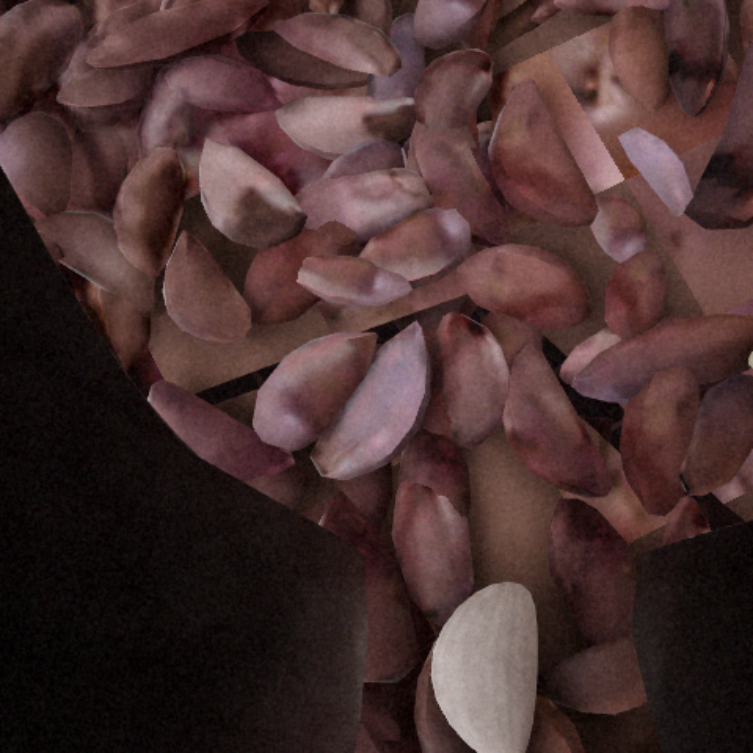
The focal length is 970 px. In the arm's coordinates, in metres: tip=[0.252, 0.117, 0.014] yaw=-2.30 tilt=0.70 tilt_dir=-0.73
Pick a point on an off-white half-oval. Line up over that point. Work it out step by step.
Off-white half-oval: pixel (488, 642)
Going straight down, the gripper lands at: (493, 587)
Offset right in the image ≈ 0.000 m
Offset up in the image ≈ -0.007 m
Image right, in the arm's axes = (cos(yaw), sin(yaw)) = (cos(-2.30), sin(-2.30)) = (-0.666, -0.746)
Image up, in the arm's axes = (-sin(yaw), cos(yaw)) = (0.746, -0.666)
Move = offset right × image right + offset up × image up = 0.000 × (-0.666, -0.746) + (-0.007) × (0.746, -0.666) = (-0.005, 0.005) m
Goal = tip + move = (0.252, 0.117) + (-0.005, 0.005) = (0.247, 0.122) m
Distance to move = √((-0.005)² + 0.005²) = 0.007 m
Already lined up (within 0.02 m)? 0.007 < 0.02, so yes
